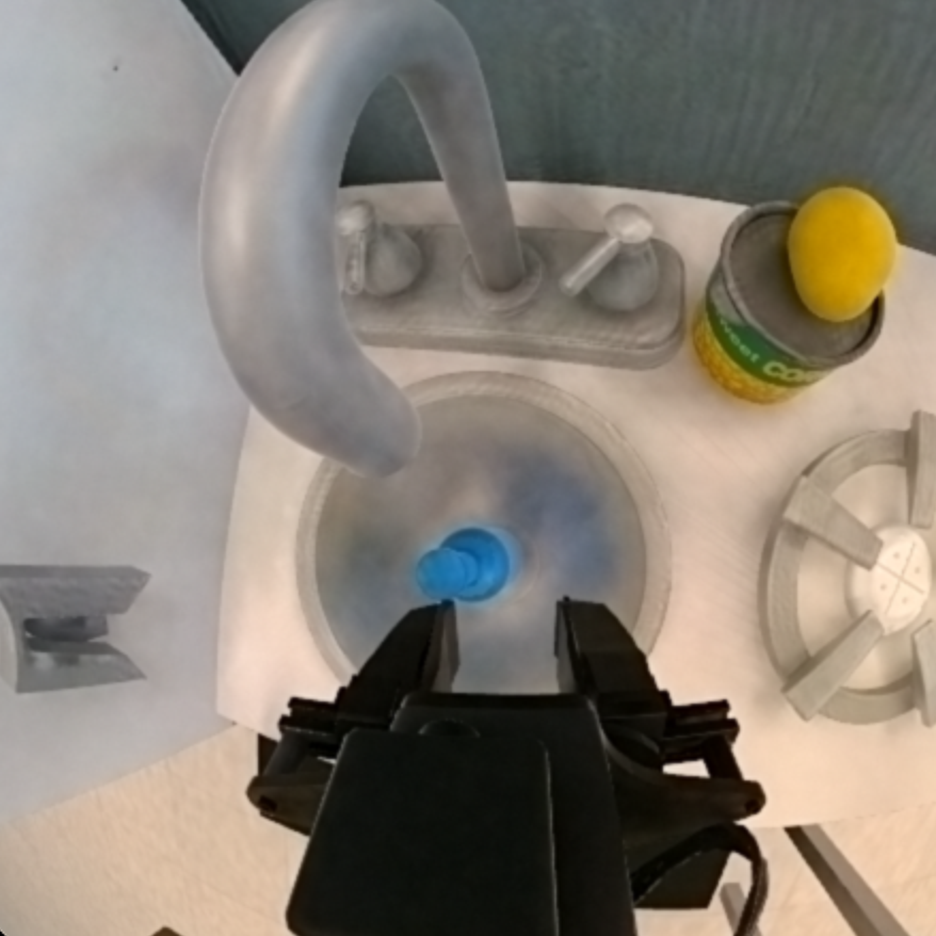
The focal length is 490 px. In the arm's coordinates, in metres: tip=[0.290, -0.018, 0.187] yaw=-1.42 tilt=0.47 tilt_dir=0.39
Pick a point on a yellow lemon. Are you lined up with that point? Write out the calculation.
Yellow lemon: at (836, 284)
Where the gripper would land: (539, 584)
Gap right in the picture: about 0.097 m
Gap up in the picture: about 0.091 m
Picture right, in the arm's axes = (cos(yaw), sin(yaw)) = (cos(-1.42), sin(-1.42)) = (0.150, -0.989)
Picture up, in the arm's axes = (-sin(yaw), cos(yaw)) = (0.989, 0.150)
Move = gap right * picture right + gap up * picture up = 0.097 * (0.150, -0.989) + 0.091 * (0.989, 0.150) = (0.105, -0.082) m
Target = tip + move = (0.290, -0.018) + (0.105, -0.082) = (0.395, -0.100) m
Distance to move = sqrt(0.105^2 + (-0.082)^2) = 0.133 m
Lined up (within 0.02 m)? 0.133 >= 0.02, so no
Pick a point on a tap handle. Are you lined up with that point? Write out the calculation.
Tap handle: at (612, 280)
Where the gripper would land: (539, 584)
Gap right in the picture: about 0.036 m
Gap up in the picture: about 0.116 m
Picture right, in the arm's axes = (cos(yaw), sin(yaw)) = (cos(-1.42), sin(-1.42)) = (0.150, -0.989)
Picture up, in the arm's axes = (-sin(yaw), cos(yaw)) = (0.989, 0.150)
Move = gap right * picture right + gap up * picture up = 0.036 * (0.150, -0.989) + 0.116 * (0.989, 0.150) = (0.120, -0.018) m
Target = tip + move = (0.290, -0.018) + (0.120, -0.018) = (0.410, -0.036) m
Distance to move = sqrt(0.120^2 + (-0.018)^2) = 0.121 m
Lined up (within 0.02 m)? 0.121 >= 0.02, so no
